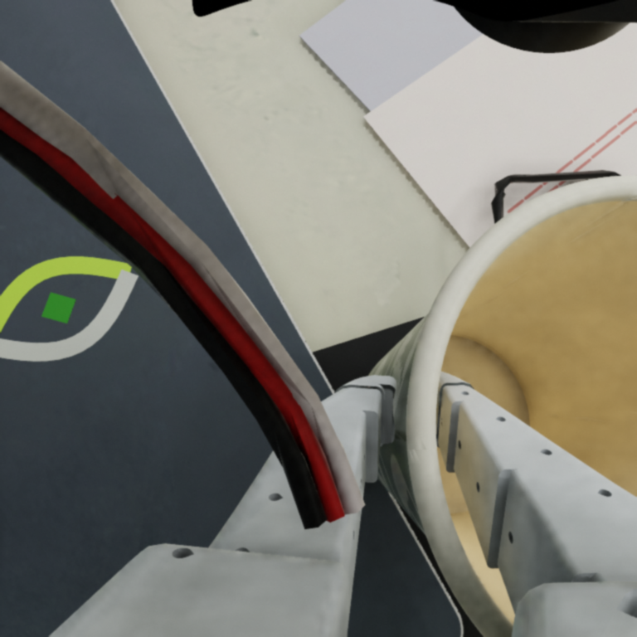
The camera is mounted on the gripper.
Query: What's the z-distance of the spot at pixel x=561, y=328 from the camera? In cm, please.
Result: Roughly 14 cm.
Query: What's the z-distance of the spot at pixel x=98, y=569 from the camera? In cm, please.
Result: Roughly 19 cm.
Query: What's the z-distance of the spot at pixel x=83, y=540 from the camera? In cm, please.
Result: Roughly 19 cm.
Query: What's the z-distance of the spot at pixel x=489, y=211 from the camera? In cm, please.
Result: Roughly 23 cm.
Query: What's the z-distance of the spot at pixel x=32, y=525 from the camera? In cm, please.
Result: Roughly 19 cm.
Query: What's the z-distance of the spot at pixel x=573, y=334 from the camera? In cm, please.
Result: Roughly 14 cm.
